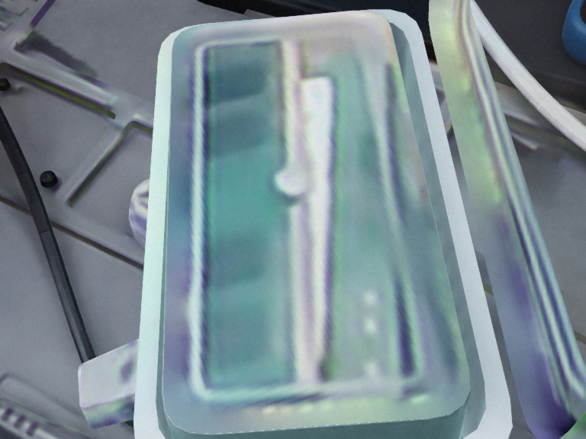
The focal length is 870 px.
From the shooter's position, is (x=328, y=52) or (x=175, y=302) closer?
(x=175, y=302)

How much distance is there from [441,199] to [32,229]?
12.4 cm

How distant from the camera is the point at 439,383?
0.330 ft

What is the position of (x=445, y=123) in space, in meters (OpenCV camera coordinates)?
(0.039, -0.025, 0.224)

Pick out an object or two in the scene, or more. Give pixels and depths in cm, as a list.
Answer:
- grey probe (12, 422): 17.6 cm

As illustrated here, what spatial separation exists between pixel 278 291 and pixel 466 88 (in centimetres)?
5.2

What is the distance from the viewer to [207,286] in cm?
11.1

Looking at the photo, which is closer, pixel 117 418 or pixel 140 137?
pixel 117 418

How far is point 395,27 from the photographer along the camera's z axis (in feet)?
0.49

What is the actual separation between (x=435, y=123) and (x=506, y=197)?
1.8 cm

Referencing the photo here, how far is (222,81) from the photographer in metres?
0.14

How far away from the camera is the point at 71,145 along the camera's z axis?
0.23 m

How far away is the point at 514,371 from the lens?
10.4 cm

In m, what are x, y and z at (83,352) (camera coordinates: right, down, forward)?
(-0.046, 0.029, 0.190)

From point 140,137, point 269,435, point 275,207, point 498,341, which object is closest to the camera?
point 269,435

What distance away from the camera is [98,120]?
0.767ft

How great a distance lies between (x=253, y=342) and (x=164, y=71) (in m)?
0.06

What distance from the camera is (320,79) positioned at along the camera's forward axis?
13.7 cm
